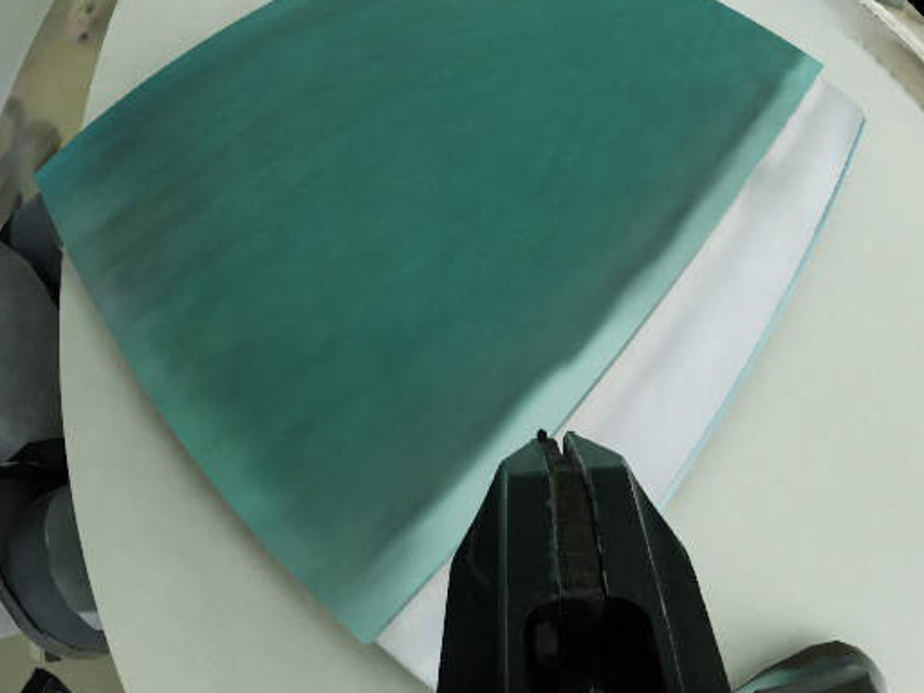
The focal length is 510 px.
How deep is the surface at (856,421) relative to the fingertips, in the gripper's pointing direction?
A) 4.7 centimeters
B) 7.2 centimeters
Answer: A) 4.7 centimeters
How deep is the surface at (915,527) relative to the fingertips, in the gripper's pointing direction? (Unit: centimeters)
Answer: 1.6 centimeters
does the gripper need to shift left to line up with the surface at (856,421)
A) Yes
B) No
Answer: B) No
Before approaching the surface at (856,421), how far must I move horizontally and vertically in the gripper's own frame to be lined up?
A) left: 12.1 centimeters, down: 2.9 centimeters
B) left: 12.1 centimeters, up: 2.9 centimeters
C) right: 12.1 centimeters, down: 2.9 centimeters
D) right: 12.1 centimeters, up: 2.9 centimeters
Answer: C) right: 12.1 centimeters, down: 2.9 centimeters
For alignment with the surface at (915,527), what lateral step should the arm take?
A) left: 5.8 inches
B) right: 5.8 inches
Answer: B) right: 5.8 inches
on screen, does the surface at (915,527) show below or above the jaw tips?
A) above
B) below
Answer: B) below
